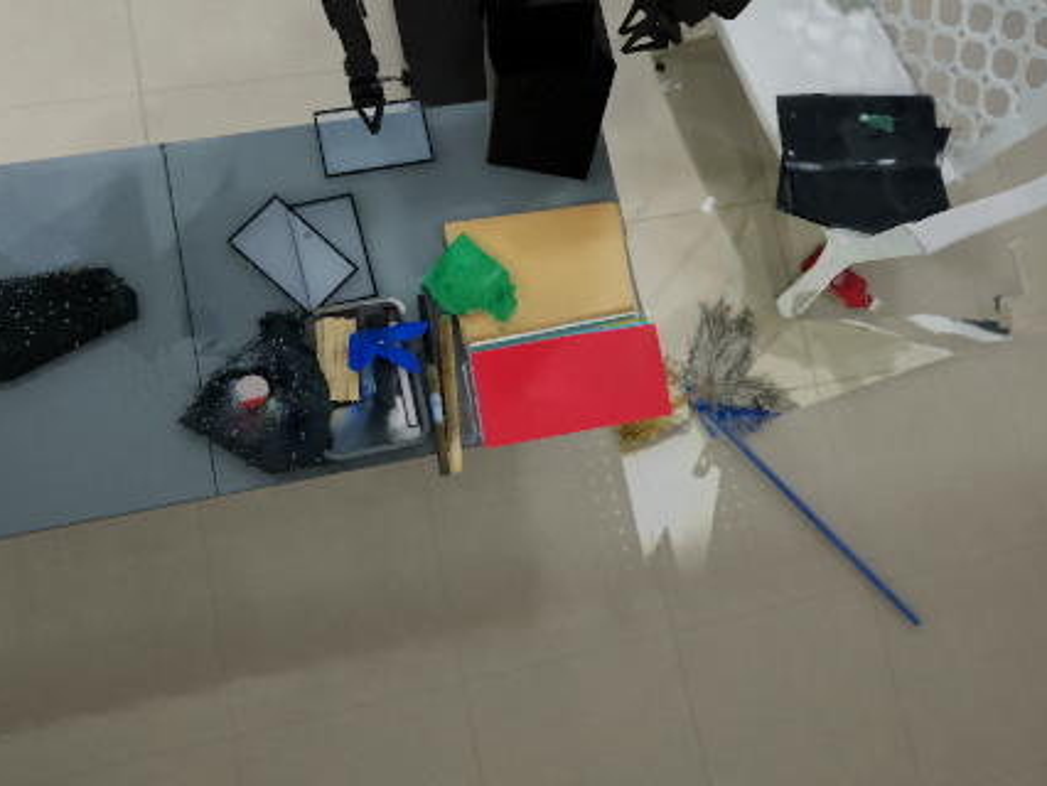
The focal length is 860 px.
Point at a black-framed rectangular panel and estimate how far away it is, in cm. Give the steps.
Position in the image: (396, 124)
Edge pixels: (320, 145), (427, 128)
Span in pixels = √((427 - 320)² + (145 - 128)²) = 108 px
True span ≈ 23.3 cm
Distance from the camera = focal length · true span / span in pixels = 860 · 23.3 / 108 = 185.5 cm
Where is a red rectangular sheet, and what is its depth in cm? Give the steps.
Position in the image: (512, 396)
Edge pixels: (474, 396), (662, 361)
Span in pixels = √((662 - 474)² + (396 - 361)²) = 191 px
True span ≈ 40.6 cm
Distance from the camera = focal length · true span / span in pixels = 860 · 40.6 / 191 = 182.8 cm
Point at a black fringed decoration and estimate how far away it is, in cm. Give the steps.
Position in the image: (261, 431)
Edge pixels: (226, 360), (331, 446)
Span in pixels = √((331 - 226)² + (446 - 360)²) = 136 px
True span ≈ 27.8 cm
Distance from the camera = focal length · true span / span in pixels = 860 · 27.8 / 136 = 175.8 cm
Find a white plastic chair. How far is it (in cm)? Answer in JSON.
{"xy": [775, 45], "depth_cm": 238.2}
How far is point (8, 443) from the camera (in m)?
1.67
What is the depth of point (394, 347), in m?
1.73
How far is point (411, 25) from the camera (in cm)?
247.0
